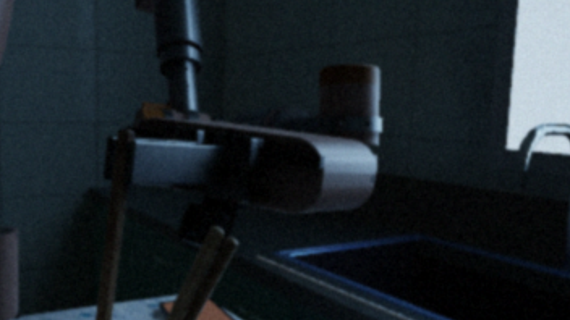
Pick the farther one: the spot at pixel (329,128) or the spot at pixel (185,131).
Answer: the spot at pixel (329,128)
Answer this for the image: the spot at pixel (219,144) closer to the camera than the spot at pixel (10,230)?
Answer: yes
depth of the spot at pixel (284,209)
In centimetres, please.
Answer: roughly 36.4 centimeters
Measure the spot at pixel (259,113) to the spot at pixel (219,144), straight line. In centimetres, please.
Answer: roughly 32.6 centimeters
How much depth separates the spot at pixel (259,113) from the spot at pixel (148,113) in centimetres?
Answer: roughly 10.6 centimeters
Can you measure the spot at pixel (185,131) to the spot at pixel (10,230) in centimetres?
Answer: roughly 27.8 centimeters
The spot at pixel (329,128) and the spot at pixel (284,209): distance in centimetres?
Answer: roughly 20.2 centimeters
